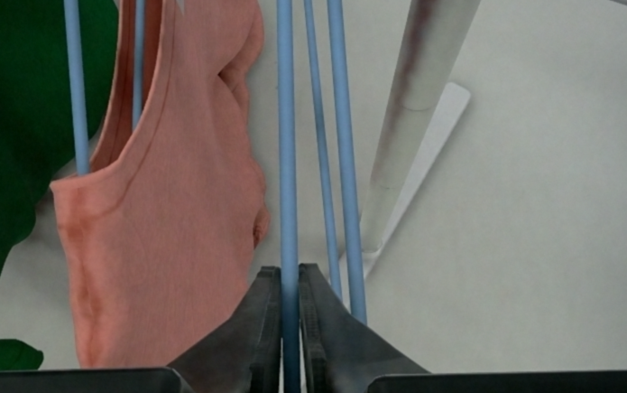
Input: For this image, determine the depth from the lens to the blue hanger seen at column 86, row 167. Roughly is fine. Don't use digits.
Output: Nineteen centimetres.
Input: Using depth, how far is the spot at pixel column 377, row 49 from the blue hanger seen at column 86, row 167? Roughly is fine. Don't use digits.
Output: Forty-seven centimetres.
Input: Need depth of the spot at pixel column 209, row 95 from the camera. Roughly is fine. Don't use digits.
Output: Fifty-three centimetres.
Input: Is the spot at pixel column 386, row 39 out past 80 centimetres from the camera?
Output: No.
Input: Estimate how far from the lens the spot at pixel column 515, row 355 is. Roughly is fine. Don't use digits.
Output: Fifty-four centimetres.
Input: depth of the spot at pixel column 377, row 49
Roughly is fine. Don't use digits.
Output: Sixty-two centimetres.
